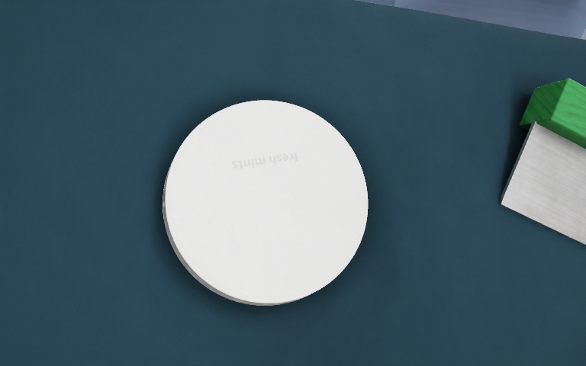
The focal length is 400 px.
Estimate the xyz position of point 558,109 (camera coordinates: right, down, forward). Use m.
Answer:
(0.122, -0.034, 0.182)

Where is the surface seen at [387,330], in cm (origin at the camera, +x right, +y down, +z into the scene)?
(4.0, 6.3, 16.8)

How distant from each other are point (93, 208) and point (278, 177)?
0.072 metres

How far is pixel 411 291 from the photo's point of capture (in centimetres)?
17.4

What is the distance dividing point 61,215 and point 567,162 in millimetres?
227

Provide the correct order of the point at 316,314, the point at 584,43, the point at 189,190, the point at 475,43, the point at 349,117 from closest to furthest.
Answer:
1. the point at 189,190
2. the point at 316,314
3. the point at 349,117
4. the point at 475,43
5. the point at 584,43

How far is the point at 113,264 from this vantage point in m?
0.149

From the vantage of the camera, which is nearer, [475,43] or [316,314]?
[316,314]

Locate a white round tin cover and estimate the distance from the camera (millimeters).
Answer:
[292,191], 145 millimeters

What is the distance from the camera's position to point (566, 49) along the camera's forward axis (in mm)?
224

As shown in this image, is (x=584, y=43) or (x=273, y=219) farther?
(x=584, y=43)

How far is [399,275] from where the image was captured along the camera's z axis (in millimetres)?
174

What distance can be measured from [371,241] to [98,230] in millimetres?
111

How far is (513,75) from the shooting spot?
8.26 inches

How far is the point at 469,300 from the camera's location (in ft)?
0.587

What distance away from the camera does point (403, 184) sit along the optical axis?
0.183 metres

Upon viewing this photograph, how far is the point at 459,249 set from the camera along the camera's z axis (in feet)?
0.600

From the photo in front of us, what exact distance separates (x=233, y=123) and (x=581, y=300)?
0.186 m
